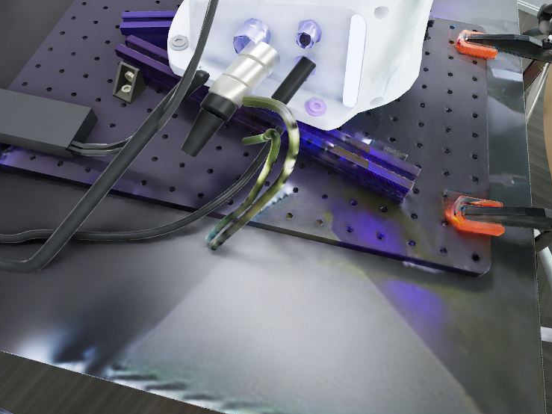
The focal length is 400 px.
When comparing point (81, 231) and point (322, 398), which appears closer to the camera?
point (322, 398)

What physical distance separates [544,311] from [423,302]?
3.342 feet

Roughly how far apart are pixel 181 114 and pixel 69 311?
0.636 feet

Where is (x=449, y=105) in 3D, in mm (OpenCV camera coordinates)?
(171, -100, 392)

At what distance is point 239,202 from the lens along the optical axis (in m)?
0.33

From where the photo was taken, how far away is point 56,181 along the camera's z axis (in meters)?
0.35

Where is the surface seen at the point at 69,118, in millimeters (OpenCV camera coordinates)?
(-180, -77, 349)

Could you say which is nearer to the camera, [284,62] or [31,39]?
[284,62]

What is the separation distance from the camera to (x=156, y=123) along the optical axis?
0.937 ft

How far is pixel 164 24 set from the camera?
0.40 m

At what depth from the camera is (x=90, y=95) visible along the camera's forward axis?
15.11 inches

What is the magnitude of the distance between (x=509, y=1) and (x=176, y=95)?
459 millimetres

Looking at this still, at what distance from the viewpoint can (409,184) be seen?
1.036 feet

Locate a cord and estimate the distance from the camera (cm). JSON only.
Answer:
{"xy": [207, 211], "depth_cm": 32.0}

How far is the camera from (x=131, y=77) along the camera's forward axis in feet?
1.23

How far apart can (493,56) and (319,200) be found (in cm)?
26.0

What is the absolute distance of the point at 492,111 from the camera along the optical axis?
404mm

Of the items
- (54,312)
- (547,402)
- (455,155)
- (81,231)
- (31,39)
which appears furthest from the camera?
(547,402)
